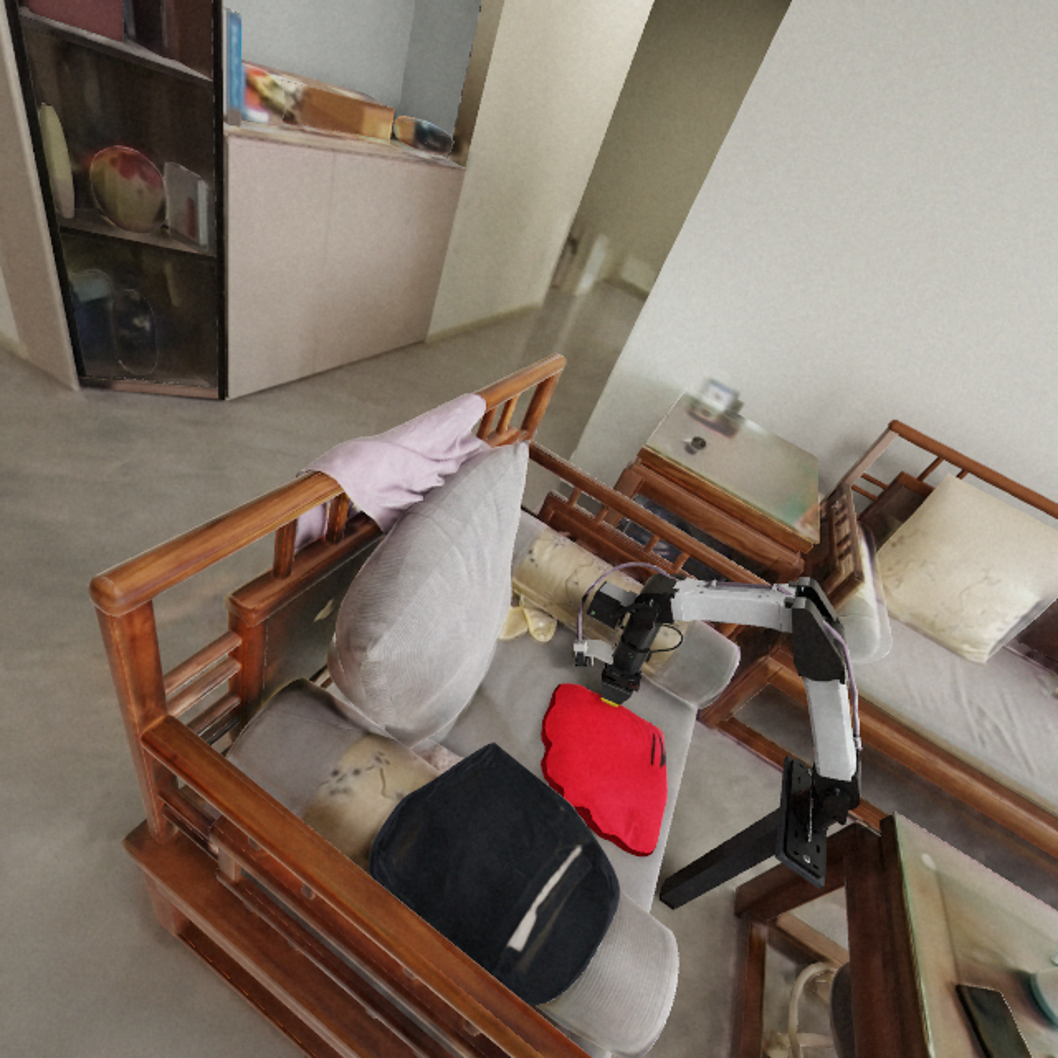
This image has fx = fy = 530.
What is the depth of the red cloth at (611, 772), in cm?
89.1
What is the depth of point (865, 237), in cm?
158.1
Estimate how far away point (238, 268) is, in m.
1.753
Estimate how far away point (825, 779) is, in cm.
85.8
